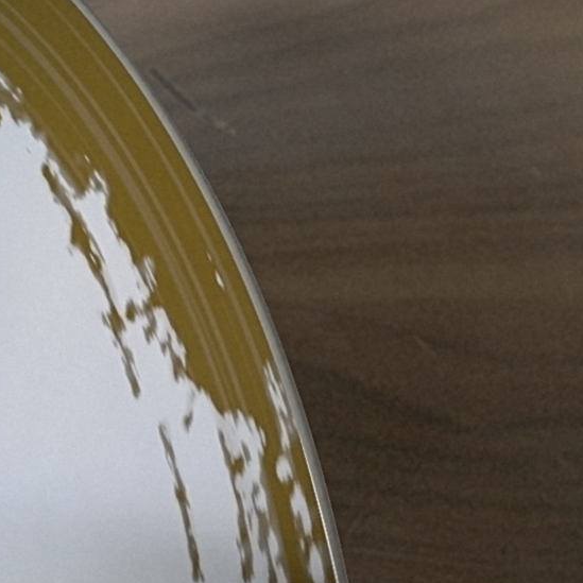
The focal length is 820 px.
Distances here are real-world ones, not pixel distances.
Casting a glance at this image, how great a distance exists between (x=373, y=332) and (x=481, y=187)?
4.8cm

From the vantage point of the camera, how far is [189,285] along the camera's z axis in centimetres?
8.7

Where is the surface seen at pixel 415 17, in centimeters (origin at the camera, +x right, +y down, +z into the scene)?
(3.4, -7.3, 22.7)

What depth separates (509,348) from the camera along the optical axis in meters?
0.206

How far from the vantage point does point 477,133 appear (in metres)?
0.216

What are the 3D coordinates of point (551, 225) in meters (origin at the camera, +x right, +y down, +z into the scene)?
(0.065, -0.016, 0.205)

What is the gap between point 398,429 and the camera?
217 mm

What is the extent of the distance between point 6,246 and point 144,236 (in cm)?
2.8

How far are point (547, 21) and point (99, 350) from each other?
160 mm

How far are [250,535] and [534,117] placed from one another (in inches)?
6.28

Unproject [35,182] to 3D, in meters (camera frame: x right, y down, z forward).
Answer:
(-0.031, -0.013, 0.105)

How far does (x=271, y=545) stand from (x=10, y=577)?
4.6 centimetres

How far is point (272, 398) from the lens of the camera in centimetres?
7.8

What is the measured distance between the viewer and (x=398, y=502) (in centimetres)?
21.5

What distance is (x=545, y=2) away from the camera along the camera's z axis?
211mm

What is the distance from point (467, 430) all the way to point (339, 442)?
0.120 ft

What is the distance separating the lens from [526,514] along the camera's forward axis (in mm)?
199

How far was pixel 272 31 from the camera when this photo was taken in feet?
0.809
